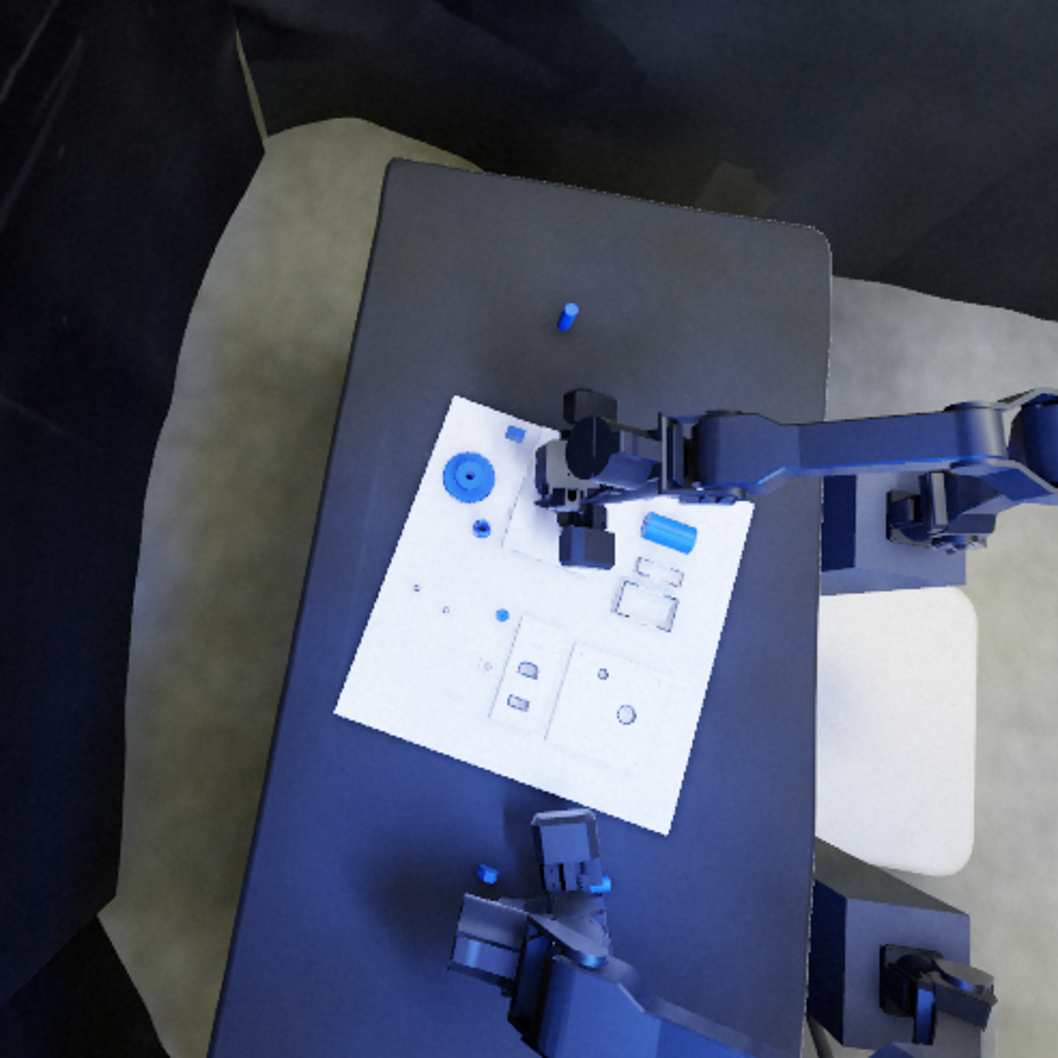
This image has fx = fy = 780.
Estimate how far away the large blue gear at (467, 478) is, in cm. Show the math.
Real span ≈ 6.3 cm
Endpoints: (442, 478), (496, 478)
Span in the image = 496 - 442 = 54 px
Depth = focal length · real span / span in the image = 780 · 6.3 / 54 = 91.0 cm
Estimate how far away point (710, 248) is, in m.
1.02
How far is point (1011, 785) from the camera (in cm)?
161.8
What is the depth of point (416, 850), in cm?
82.2
